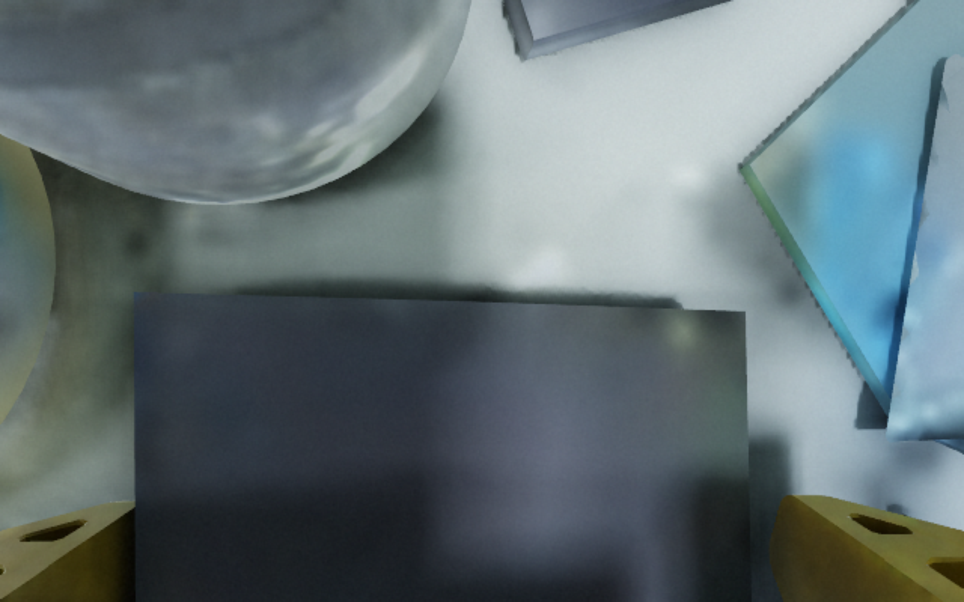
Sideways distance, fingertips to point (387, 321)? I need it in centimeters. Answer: Lining my fingers up with point (387, 321) takes a sideways move of 1.1 cm left.
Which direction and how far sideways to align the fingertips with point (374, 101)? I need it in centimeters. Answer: Measured left/right from the fingertips, point (374, 101) sits 1.2 cm left.
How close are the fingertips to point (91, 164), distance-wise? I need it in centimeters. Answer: Point (91, 164) sits 7.2 cm from the gripper's fingertips.
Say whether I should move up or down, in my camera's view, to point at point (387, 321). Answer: To aim directly at point (387, 321), the end effector must shift, in its own camera frame, up.
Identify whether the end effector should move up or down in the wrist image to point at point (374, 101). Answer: Judging by the wrist camera, the tool tip reaches alignment with point (374, 101) by moving up.
